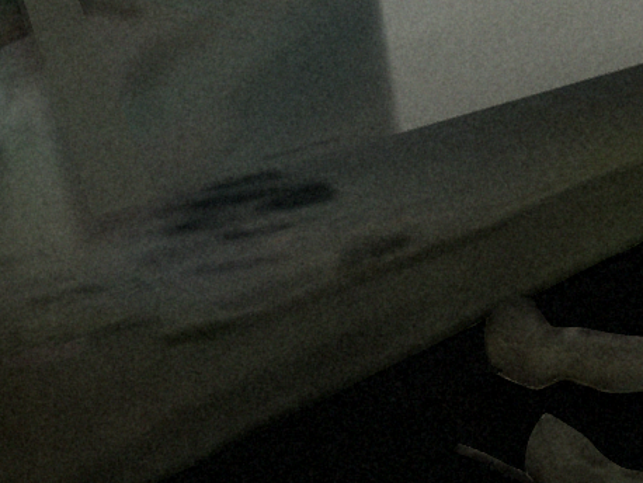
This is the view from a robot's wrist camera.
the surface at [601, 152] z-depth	9.0 in
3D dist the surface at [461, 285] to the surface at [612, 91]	1.8 in
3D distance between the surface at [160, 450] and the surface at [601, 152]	3.7 in
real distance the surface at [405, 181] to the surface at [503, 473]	2.0 in
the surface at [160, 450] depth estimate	8.2 in
